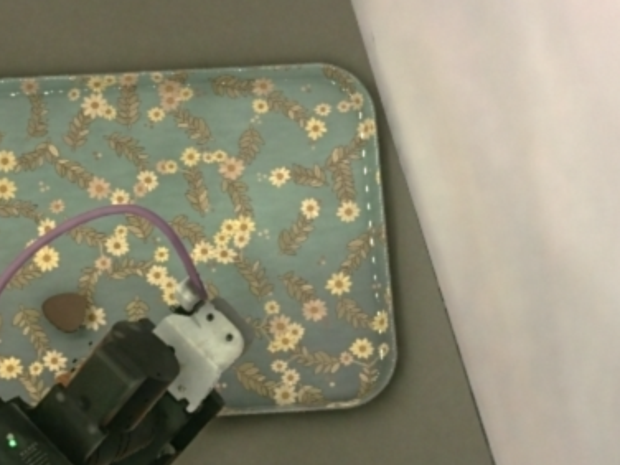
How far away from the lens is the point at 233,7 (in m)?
2.264

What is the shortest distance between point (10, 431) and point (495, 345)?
0.416 meters

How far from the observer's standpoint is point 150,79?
2.223 metres

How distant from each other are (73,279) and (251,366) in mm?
159

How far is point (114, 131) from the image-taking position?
2214mm

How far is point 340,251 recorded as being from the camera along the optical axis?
2.193 meters

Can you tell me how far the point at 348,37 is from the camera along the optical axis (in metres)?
2.261

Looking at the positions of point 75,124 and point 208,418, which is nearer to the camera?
point 208,418

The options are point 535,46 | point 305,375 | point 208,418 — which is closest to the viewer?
point 535,46

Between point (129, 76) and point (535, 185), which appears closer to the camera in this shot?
point (535, 185)

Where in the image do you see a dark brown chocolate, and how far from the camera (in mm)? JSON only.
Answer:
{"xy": [70, 305], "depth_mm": 2149}

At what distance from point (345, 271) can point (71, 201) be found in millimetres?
228

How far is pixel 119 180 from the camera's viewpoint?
86.62 inches

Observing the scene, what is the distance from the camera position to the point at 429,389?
7.110 feet

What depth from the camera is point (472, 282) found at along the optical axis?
2.075 metres

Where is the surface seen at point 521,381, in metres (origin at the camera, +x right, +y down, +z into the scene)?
(0.155, 0.109, 1.989)

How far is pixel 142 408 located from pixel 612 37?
1.622 ft

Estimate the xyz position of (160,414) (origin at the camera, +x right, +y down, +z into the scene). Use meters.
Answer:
(-0.108, 0.132, 1.959)
